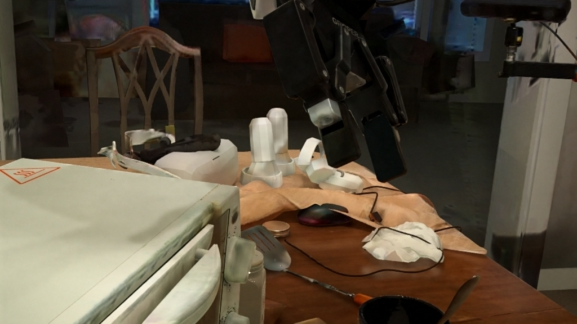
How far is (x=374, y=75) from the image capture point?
48.1 centimetres

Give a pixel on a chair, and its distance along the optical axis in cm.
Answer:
(145, 41), 229.5 cm

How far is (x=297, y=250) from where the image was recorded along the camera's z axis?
3.213 feet

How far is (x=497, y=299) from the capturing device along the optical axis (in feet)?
2.828

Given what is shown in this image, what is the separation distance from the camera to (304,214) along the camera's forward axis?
1.071 m

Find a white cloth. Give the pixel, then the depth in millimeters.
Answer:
(400, 247), 959 millimeters

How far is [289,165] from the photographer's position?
4.327ft

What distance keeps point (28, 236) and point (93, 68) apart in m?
1.870

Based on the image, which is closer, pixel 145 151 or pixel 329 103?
pixel 329 103

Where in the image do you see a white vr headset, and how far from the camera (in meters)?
(203, 154), 1.152 meters

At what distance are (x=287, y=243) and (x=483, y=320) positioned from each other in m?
0.313

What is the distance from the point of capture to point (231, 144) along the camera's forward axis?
1231mm

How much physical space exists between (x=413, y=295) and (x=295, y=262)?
0.562ft

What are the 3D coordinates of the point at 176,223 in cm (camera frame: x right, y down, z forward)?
(-8.5, 4.7, 50.8)

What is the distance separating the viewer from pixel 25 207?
0.522 m

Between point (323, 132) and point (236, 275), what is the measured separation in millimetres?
209

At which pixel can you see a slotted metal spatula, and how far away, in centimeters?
(279, 257), 92.7 centimeters

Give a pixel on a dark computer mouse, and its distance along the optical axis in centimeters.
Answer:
[333,216], 107.1 centimeters

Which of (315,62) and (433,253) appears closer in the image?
(315,62)

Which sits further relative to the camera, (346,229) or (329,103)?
(346,229)

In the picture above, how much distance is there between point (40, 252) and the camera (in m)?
0.443

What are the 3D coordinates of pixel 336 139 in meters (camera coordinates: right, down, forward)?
(0.030, -0.014, 0.424)
